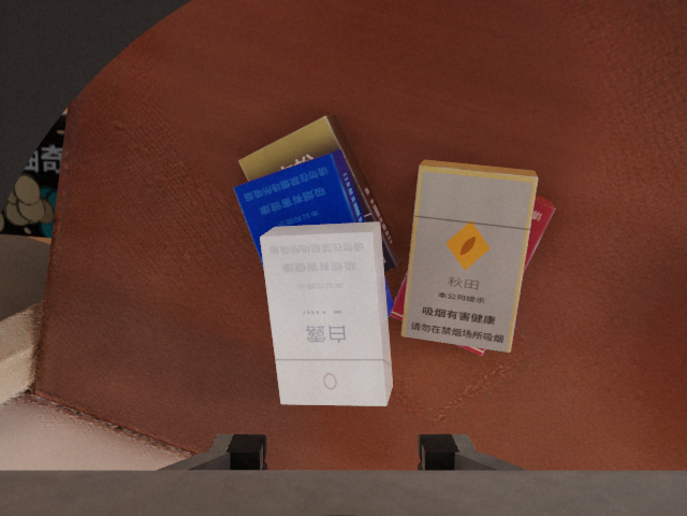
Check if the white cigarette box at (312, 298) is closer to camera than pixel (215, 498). No.
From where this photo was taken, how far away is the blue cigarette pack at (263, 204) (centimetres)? 32.7 cm, roughly.
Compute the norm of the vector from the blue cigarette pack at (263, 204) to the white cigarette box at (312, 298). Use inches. Around 2.2 in, point to point.
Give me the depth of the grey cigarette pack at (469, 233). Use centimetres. The camera is 30.9 cm from the grey cigarette pack at (469, 233).
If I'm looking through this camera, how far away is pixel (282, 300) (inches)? 12.3 in or so.
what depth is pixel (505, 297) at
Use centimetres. I'd say 31.3 cm.
